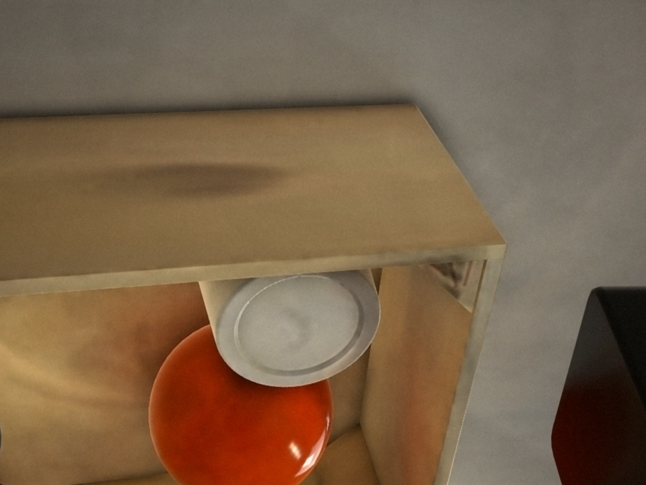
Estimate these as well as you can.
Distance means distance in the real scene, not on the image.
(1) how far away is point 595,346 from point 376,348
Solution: 18.0cm
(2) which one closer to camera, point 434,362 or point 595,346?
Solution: Point 595,346
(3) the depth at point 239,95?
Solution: 20.6cm
